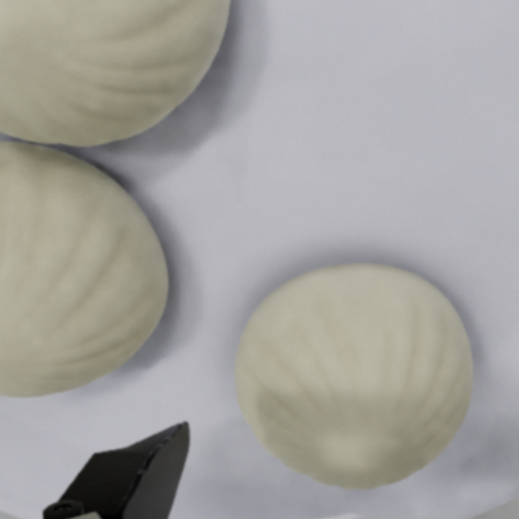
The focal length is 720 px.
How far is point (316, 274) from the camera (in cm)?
22.3
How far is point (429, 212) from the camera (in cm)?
22.2
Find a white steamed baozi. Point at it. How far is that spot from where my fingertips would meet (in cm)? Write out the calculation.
Where the fingertips would meet: pixel (359, 422), depth ≈ 19.2 cm
White steamed baozi: pixel (341, 336), depth ≈ 20.8 cm
Forward = object depth - fingertip depth = 20.8 - 19.2 = 1.6 cm
Right of the fingertips ≈ -0.4 cm
Down from the fingertips ≈ -2.2 cm
Straight-line distance = sqrt(forward^2 + right^2 + down^2) = sqrt(1.6^2 + (-0.4)^2 + (-2.2)^2) = 2.7 cm
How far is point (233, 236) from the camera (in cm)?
22.6
